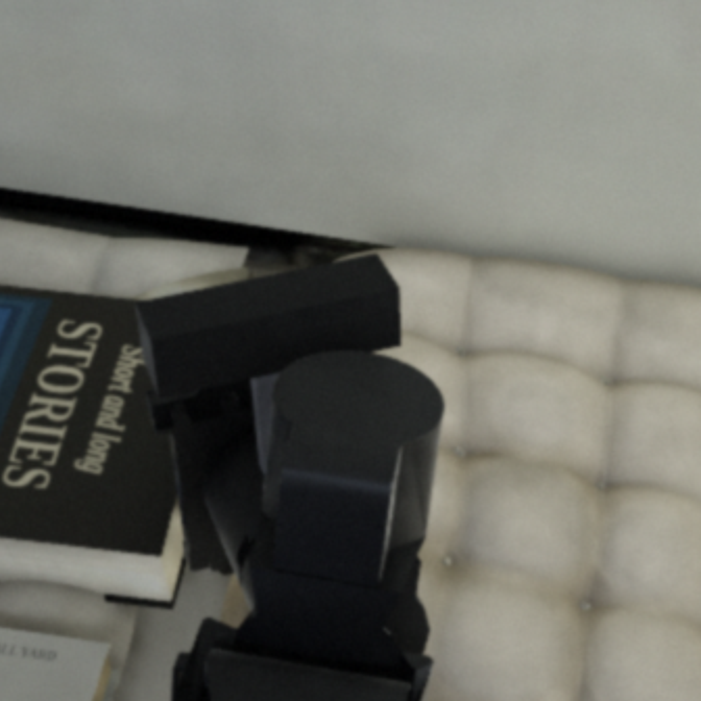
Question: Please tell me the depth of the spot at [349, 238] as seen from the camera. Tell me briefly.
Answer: 855 mm or so.

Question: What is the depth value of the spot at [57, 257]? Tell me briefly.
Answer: The depth is 832 mm.

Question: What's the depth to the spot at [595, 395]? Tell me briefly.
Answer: The camera is 789 mm from the spot at [595, 395].

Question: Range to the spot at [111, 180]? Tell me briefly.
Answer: Its depth is about 850 mm.

